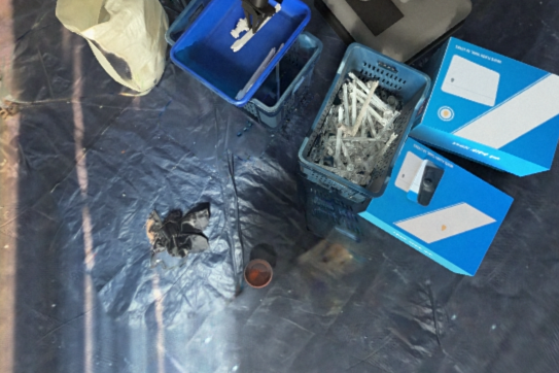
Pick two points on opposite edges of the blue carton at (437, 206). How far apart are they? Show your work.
Actual size ≈ 36.3 cm
Edge pixels: (413, 247), (460, 168)
Size in pixels = √((460 − 413)² + (247 − 168)²) = 92 px
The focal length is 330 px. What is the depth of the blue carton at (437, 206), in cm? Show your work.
Distance from the camera = focal length × actual size / size in pixels = 330 × 36.3 / 92 = 130.2 cm
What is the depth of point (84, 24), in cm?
120.9
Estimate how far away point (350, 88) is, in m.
1.335
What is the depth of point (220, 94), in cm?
111.5
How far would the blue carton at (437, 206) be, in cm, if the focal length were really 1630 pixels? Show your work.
Distance from the camera = focal length × actual size / size in pixels = 1630 × 36.3 / 92 = 643.1 cm
